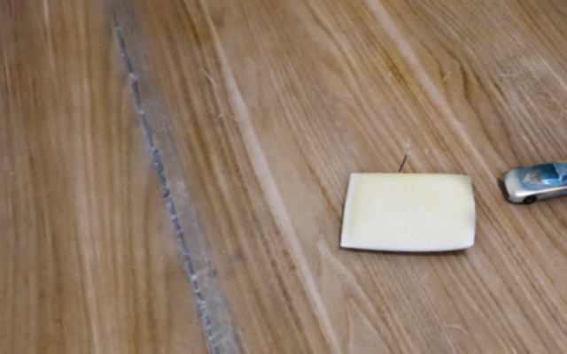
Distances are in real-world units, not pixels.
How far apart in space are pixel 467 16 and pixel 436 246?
292 millimetres

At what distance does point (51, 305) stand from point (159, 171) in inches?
6.06

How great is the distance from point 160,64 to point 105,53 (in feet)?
0.227

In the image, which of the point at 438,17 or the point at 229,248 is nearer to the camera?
the point at 229,248

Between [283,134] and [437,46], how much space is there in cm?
18.2

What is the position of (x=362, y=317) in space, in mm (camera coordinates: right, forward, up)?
(60, 562, -106)

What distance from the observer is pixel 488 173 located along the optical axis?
62.9 cm

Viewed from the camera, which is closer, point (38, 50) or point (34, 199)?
point (34, 199)

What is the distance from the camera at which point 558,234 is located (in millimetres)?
583

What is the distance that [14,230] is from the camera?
0.665m

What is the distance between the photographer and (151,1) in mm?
850

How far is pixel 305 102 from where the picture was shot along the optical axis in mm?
714

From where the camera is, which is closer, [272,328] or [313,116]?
[272,328]

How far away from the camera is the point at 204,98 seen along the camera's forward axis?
29.01 inches

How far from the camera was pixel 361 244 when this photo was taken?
0.591 m

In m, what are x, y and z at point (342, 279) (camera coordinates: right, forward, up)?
(0.046, 0.585, -0.081)

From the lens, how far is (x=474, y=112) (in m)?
0.675

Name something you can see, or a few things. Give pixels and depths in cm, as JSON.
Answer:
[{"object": "toy car", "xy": [516, 188], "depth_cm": 60.0}, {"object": "pale yellow sponge", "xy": [416, 224], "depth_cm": 58.7}]
